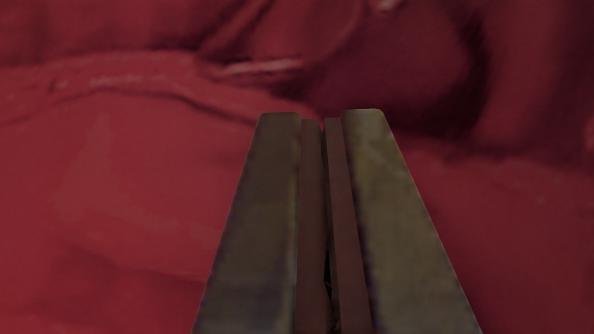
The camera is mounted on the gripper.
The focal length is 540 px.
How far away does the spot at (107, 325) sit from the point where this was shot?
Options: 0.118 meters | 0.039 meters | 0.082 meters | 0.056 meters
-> 0.118 meters
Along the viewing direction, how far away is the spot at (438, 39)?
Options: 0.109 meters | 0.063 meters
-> 0.109 meters
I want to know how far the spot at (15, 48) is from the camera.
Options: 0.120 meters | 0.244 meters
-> 0.120 meters
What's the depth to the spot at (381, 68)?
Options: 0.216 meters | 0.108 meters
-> 0.108 meters
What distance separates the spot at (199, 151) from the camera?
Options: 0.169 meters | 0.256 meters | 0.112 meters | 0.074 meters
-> 0.112 meters
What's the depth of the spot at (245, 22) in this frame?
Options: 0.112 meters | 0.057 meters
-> 0.112 meters
